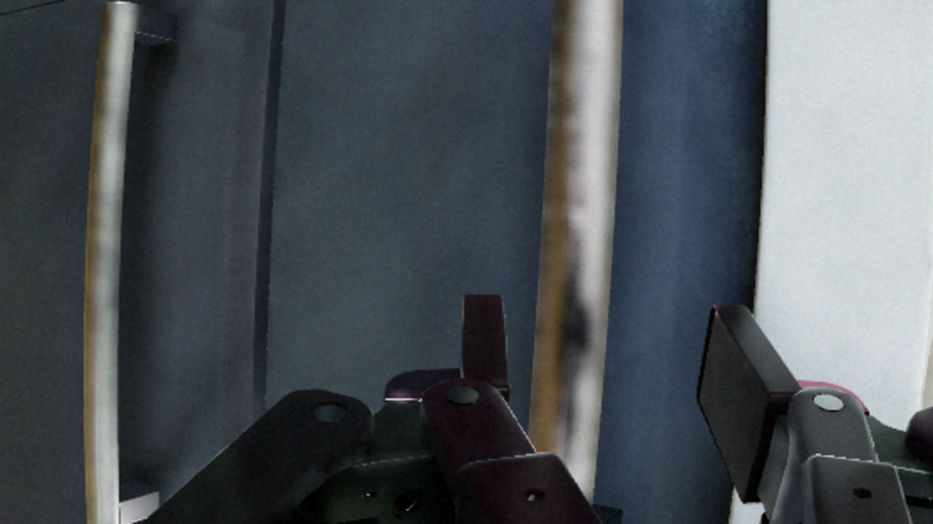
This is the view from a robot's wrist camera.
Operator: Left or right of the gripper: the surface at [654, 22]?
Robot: Right.
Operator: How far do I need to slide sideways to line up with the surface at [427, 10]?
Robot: 3.7 cm left.
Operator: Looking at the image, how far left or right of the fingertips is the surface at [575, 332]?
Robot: 0.3 cm left.
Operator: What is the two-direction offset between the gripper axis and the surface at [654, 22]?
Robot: 2.0 cm right, 5.7 cm up.
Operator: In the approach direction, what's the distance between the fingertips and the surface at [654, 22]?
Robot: 6.2 cm.
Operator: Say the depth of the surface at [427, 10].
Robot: 24.0 cm.
